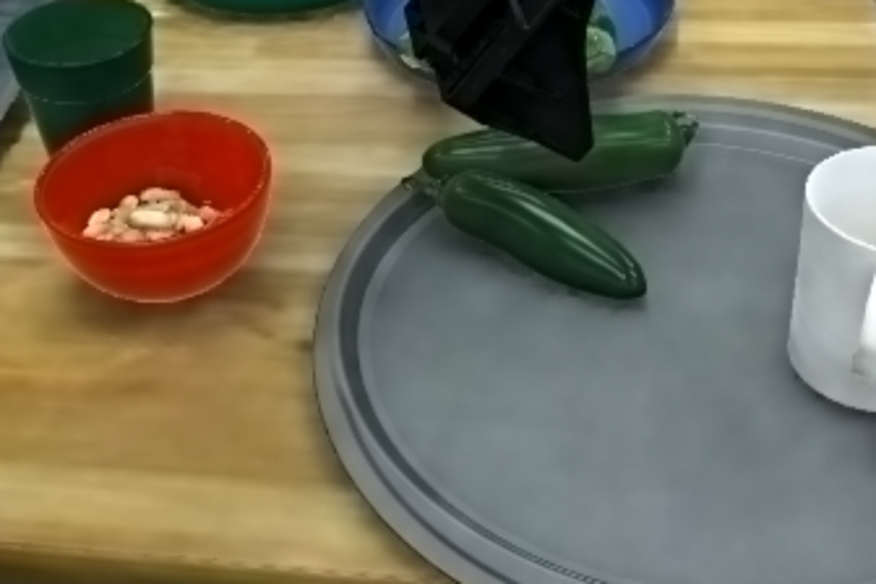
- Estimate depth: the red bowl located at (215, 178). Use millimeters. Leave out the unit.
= 648
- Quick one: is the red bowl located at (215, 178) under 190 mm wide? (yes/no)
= Yes
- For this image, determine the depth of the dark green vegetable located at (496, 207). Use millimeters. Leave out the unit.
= 600
